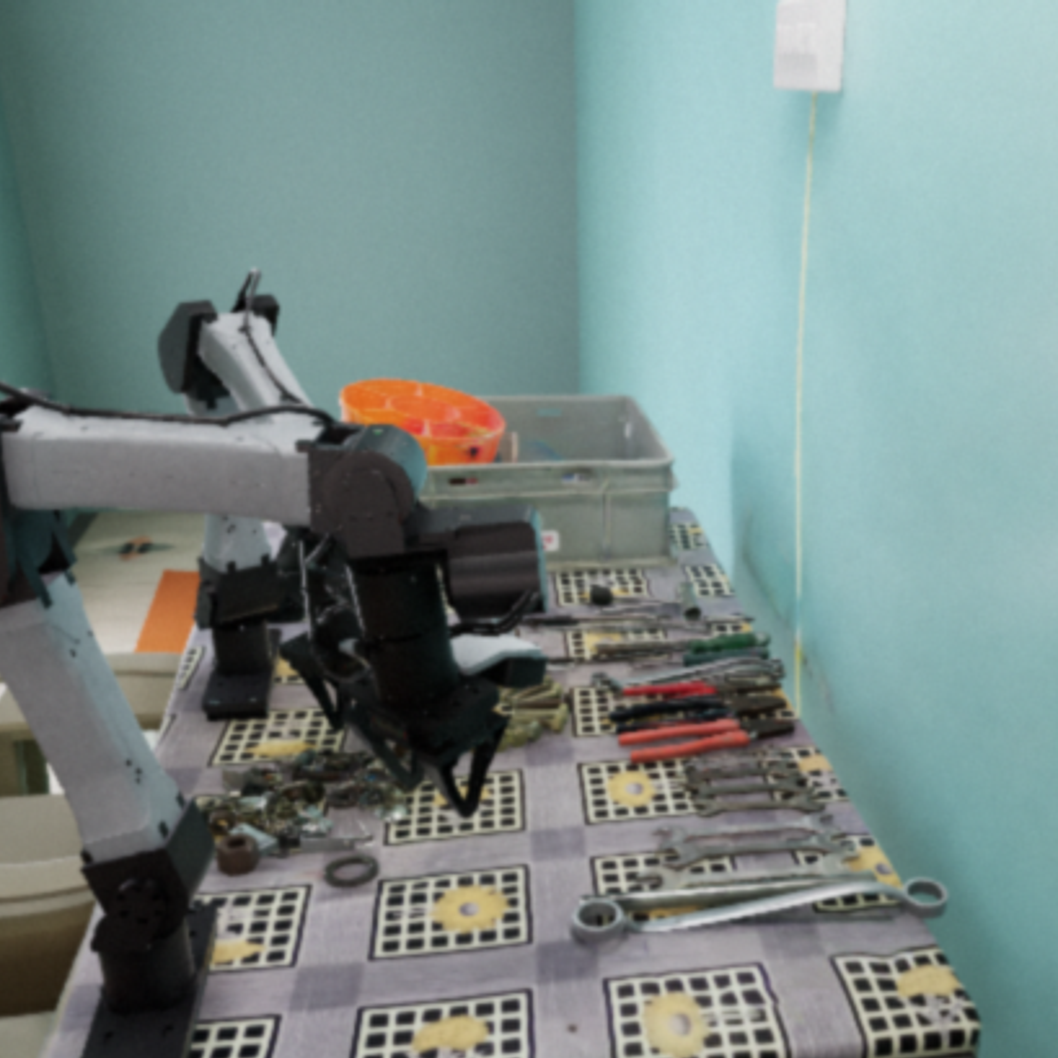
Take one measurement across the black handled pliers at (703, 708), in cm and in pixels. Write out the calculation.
Real span ≈ 21.2 cm
Edges: (607, 720), (786, 698)
Apparent span = √((786 - 607)² + (720 - 698)²) = 180 px
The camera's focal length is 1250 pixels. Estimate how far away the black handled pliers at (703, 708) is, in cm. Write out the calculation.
Depth = focal length · real span / apparent span = 1250 · 21.2 / 180 = 147.2 cm
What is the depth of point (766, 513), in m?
1.88
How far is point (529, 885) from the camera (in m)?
1.12
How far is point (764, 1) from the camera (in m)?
1.72
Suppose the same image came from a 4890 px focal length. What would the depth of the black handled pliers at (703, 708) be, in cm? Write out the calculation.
Depth = focal length · real span / apparent span = 4890 · 21.2 / 180 = 575.9 cm
